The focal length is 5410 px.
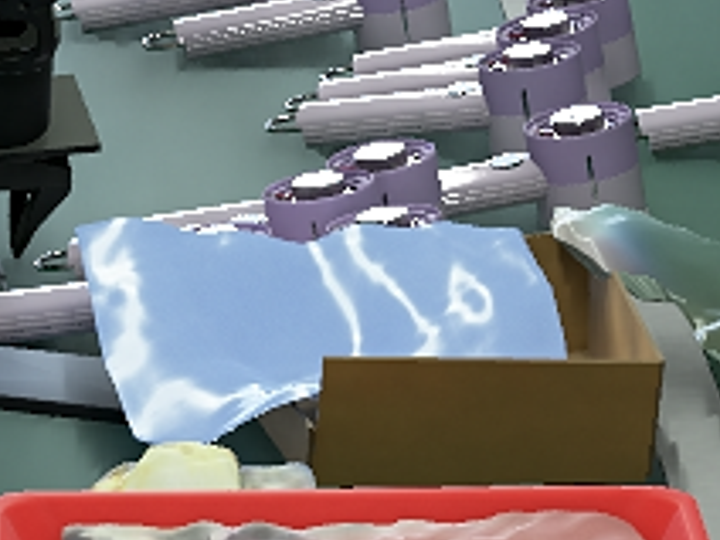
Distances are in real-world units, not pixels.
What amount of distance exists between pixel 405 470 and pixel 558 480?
7.8 centimetres

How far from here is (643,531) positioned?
253.6cm

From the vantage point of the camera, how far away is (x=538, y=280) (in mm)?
2864

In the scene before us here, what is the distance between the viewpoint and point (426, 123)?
327.1 cm

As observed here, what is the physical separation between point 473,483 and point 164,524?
24.6 centimetres

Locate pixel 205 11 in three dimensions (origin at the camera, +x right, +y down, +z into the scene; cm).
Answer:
(-10.1, -16.9, 354.9)

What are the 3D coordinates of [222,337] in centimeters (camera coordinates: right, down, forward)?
(-7.1, 3.5, 280.3)

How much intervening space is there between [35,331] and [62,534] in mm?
408

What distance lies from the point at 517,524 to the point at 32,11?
54.3 centimetres

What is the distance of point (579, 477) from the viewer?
273.6cm

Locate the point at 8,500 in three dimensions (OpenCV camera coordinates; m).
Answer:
(-0.165, 0.109, 2.544)

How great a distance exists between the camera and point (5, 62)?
2.954m

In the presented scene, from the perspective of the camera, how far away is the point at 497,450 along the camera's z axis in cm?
272.4

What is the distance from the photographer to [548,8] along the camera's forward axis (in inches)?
132.43

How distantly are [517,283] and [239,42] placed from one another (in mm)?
653

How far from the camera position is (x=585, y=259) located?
2858 mm

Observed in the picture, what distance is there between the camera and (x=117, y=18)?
354.2 centimetres
